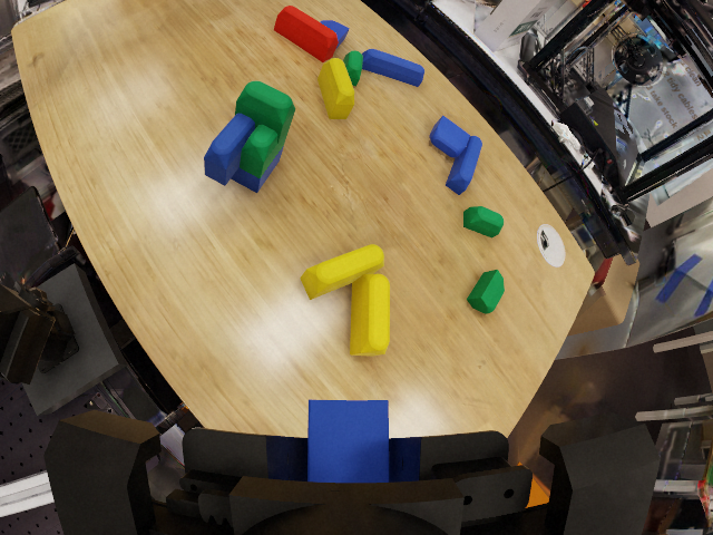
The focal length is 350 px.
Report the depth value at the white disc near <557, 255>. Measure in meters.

0.640

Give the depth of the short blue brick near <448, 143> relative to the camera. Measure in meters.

0.575

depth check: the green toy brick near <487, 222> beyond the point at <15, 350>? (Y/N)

Y

